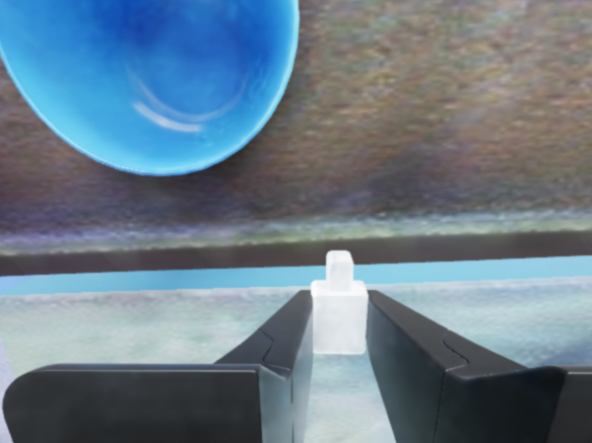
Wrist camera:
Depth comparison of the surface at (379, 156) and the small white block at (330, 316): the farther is the surface at (379, 156).
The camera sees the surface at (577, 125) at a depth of 16 cm.
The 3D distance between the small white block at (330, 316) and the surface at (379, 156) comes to 9 cm.
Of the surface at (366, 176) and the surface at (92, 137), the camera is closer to the surface at (92, 137).
